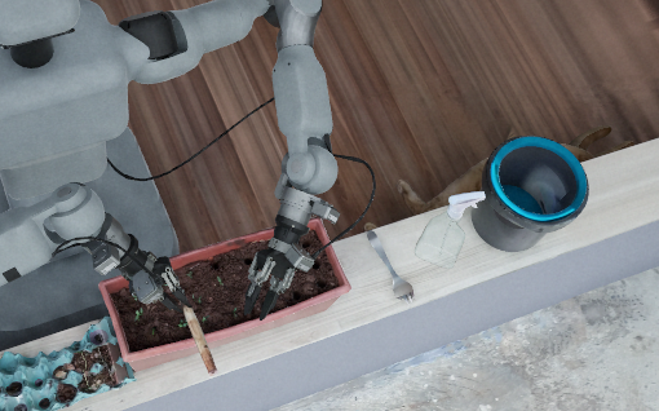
which is nearer, the wooden stick at pixel (x=203, y=345) or the dark round container at pixel (x=516, y=186)
the wooden stick
How far off is the terracotta planter at pixel (x=317, y=303) from whoever took this picture in meters?
about 2.3 m
Which is further into the scene, the steel fork at pixel (x=401, y=287) or the surface at (x=350, y=164)?
the surface at (x=350, y=164)
Could you estimate how much farther the surface at (x=429, y=87) is from the camera than the teal egg carton at pixel (x=43, y=387) in meters?
about 1.2 m
Find the depth of the clear spray bottle at pixel (x=443, y=234). Answer in meters.
about 2.5 m
How far does the camera sit from the surface at (x=181, y=80) in meters?
about 3.4 m
